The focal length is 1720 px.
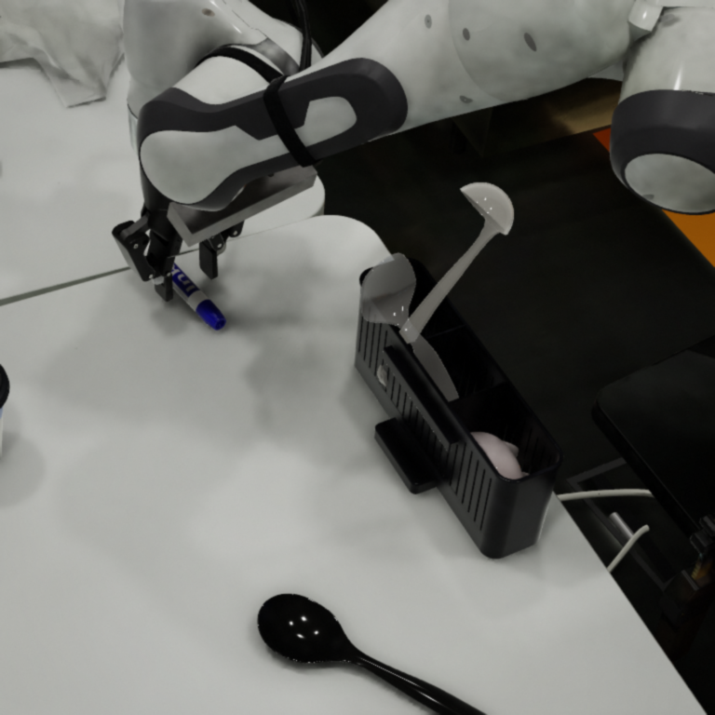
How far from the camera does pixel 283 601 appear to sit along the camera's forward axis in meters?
1.391

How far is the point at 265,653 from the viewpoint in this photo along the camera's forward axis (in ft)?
4.511

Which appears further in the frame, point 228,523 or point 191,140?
point 228,523

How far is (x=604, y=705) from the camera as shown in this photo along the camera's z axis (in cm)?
136.3

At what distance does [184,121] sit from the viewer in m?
1.292

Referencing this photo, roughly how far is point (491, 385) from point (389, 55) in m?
0.373

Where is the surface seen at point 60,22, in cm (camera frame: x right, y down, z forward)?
(-32.6, -36.7, 188.2)

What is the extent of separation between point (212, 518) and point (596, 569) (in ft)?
1.075

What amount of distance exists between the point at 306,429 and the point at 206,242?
21.1 centimetres

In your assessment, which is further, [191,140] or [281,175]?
[281,175]

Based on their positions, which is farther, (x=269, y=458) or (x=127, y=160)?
(x=127, y=160)

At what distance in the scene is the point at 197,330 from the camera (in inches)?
63.20

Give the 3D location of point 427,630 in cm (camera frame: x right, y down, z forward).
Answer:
(5.7, 22.2, 139.9)

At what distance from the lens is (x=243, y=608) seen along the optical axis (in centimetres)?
140.2

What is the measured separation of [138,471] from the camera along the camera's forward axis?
149.0cm

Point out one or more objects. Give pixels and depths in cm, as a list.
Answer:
- translucent spoon (503, 209): 144.7 cm
- black spoon (309, 633): 138.6 cm
- blue white marker (194, 296): 161.1 cm
- translucent utensil (391, 282): 144.4 cm

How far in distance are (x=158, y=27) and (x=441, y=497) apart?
466 mm

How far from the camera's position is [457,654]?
4.545ft
